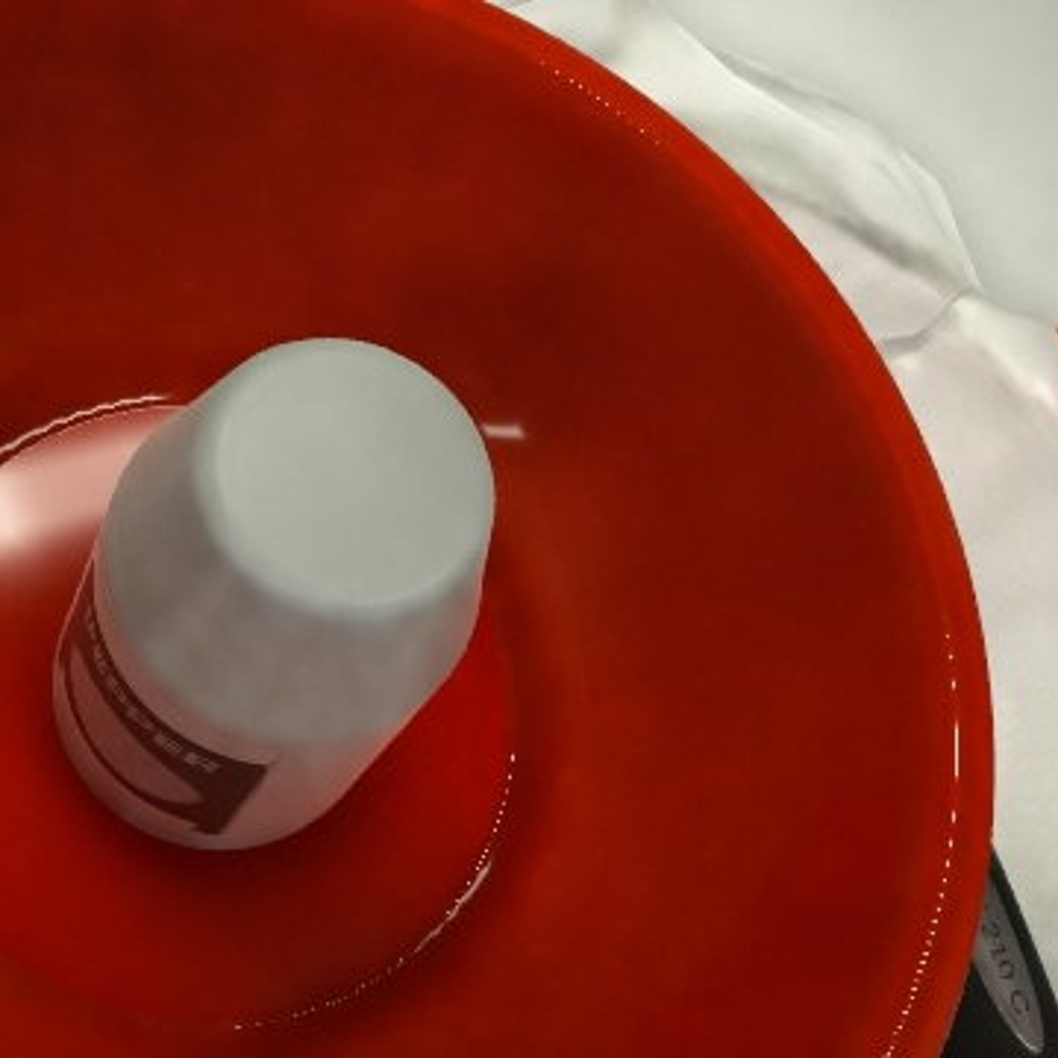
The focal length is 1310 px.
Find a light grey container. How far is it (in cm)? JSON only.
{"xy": [298, 659], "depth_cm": 11.5}
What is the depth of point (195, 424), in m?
0.114
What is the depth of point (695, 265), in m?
0.171
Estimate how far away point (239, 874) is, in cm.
16.8
